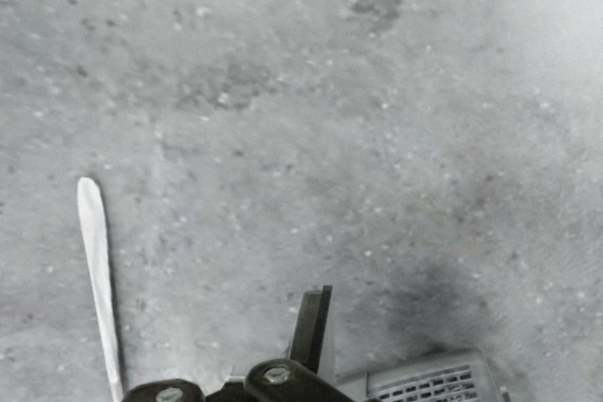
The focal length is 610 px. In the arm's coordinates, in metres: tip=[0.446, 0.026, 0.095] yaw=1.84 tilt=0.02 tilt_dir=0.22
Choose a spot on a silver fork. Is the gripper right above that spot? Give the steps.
Silver fork: pixel (98, 221)
Where the gripper would land: (440, 179)
Offset right in the image ≈ -0.165 m
Offset up in the image ≈ -0.021 m
Image right, in the arm's axes = (cos(yaw), sin(yaw)) = (cos(1.84), sin(1.84)) = (-0.266, 0.964)
Image up, in the arm's axes = (-sin(yaw), cos(yaw)) = (-0.964, -0.266)
Move = offset right · image right + offset up · image up = -0.165 · (-0.266, 0.964) + (-0.021) · (-0.964, -0.266) = (0.064, -0.153) m
New position = tip + move = (0.446, 0.026) + (0.064, -0.153) = (0.510, -0.127) m
Length of the move = √(0.064² + (-0.153)²) = 0.166 m
Lined up (within 0.02 m)? 0.166 ≥ 0.02, so no
